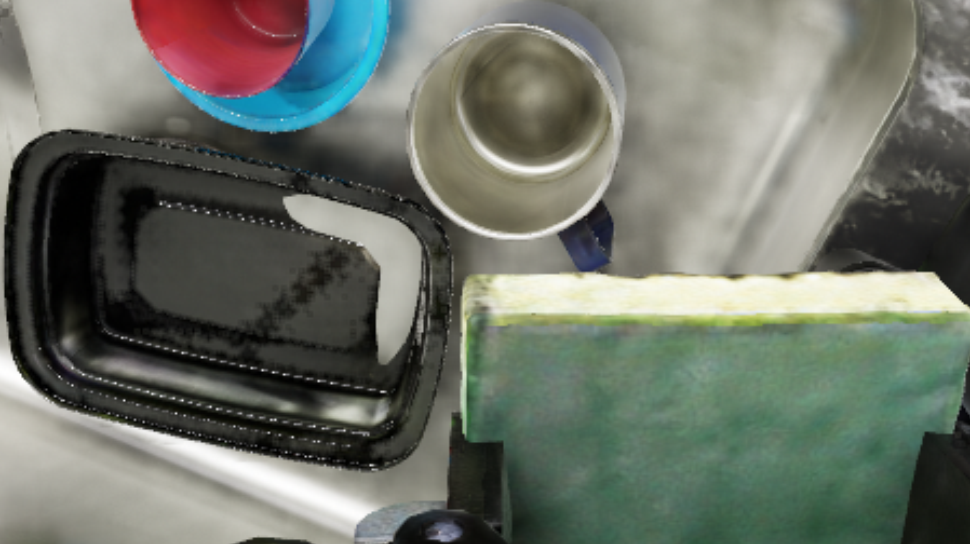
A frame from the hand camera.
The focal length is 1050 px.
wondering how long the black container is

23.2 centimeters.

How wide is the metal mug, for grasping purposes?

9.0 centimeters.

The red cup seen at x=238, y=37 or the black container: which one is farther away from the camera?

The black container.

